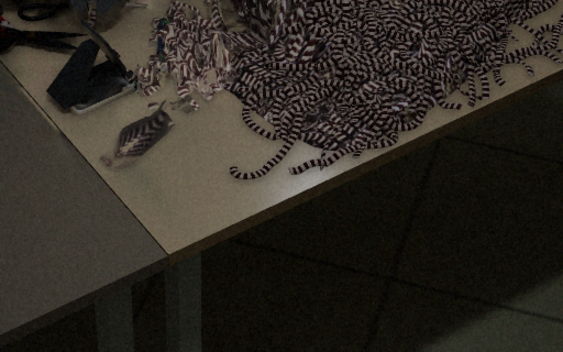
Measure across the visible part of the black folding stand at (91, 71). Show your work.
Real size: about 12.1 cm
Edges: (59, 104), (114, 50)
Size in pixels = sqrt((114 - 59)^2 + (104 - 50)^2) = 77 px
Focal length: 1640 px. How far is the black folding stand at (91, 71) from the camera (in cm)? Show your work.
Distance from the camera = focal length * real size / size in pixels = 1640 * 12.1 / 77 = 257.7 cm
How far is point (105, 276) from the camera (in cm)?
228.5
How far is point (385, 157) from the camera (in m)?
2.489
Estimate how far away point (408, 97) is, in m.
2.533
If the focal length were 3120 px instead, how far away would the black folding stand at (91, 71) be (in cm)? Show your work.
Distance from the camera = focal length * real size / size in pixels = 3120 * 12.1 / 77 = 490.3 cm
